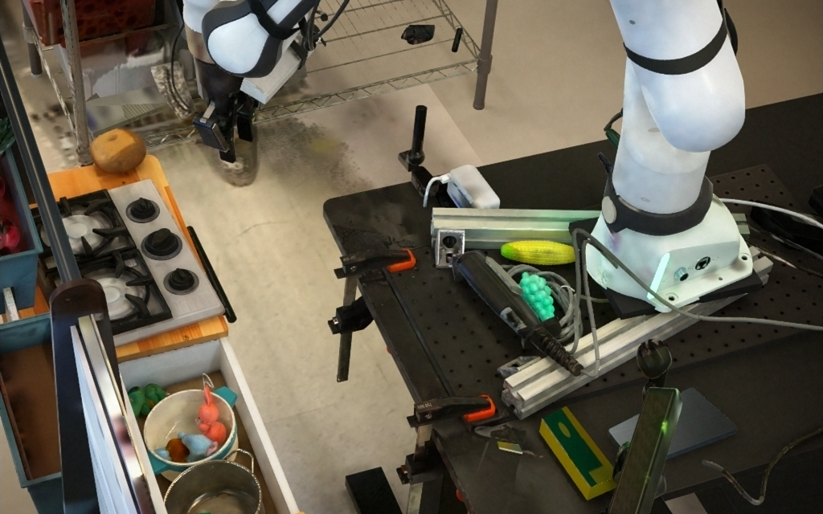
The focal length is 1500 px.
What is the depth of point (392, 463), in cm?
269.1
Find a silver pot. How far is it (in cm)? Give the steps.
Position in the image: (241, 478)
Edges: (172, 481), (258, 481)
Span in the image = 258 - 172 = 86 px
True span ≈ 11.5 cm
Depth = focal length × true span / span in the image = 1500 × 11.5 / 86 = 200.6 cm
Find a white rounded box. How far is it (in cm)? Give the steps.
Position in the image: (472, 189)
Edges: (455, 203), (486, 181)
Span in the image = √((486 - 455)² + (203 - 181)²) = 38 px
True span ≈ 5.3 cm
Depth = focal length × true span / span in the image = 1500 × 5.3 / 38 = 209.2 cm
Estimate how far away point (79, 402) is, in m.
1.590
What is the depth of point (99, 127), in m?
3.040
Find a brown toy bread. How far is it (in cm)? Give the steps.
Position in the image: (111, 159)
Edges: (91, 160), (144, 142)
Span in the image = √((144 - 91)² + (160 - 142)²) = 56 px
True span ≈ 8.5 cm
Depth = focal length × true span / span in the image = 1500 × 8.5 / 56 = 227.7 cm
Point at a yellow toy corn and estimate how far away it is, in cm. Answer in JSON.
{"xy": [542, 257], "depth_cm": 200.8}
